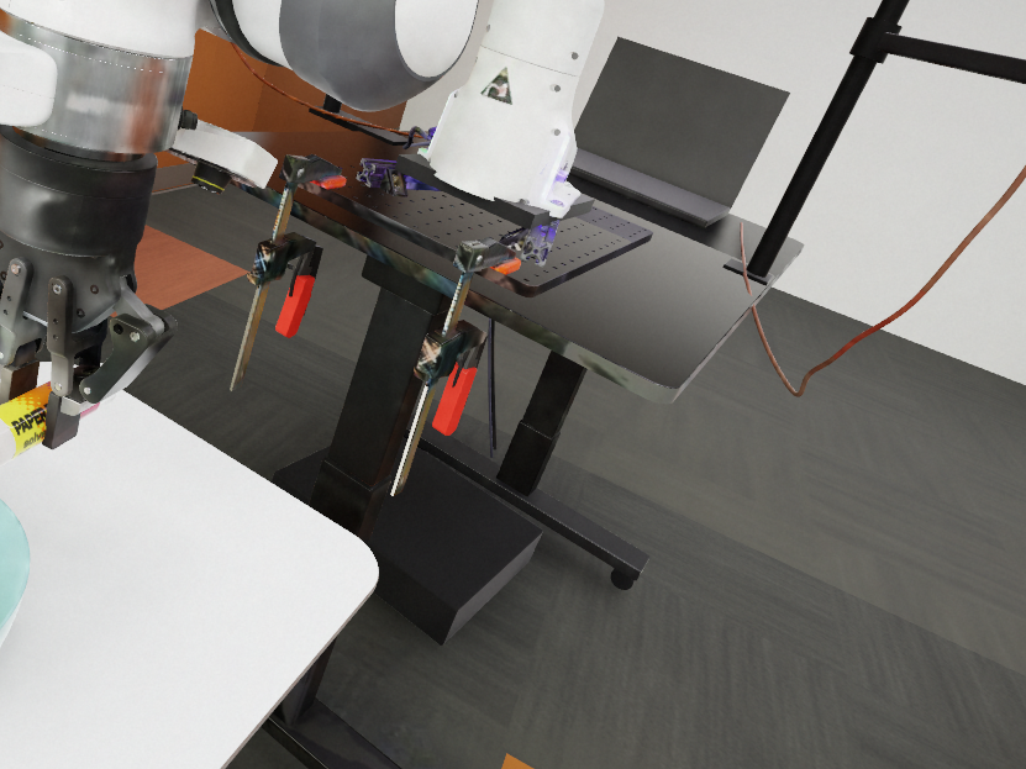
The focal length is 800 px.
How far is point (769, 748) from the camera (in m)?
1.412
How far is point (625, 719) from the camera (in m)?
1.375
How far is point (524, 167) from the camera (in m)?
0.835
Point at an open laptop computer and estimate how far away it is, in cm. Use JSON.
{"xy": [656, 114], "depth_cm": 155.3}
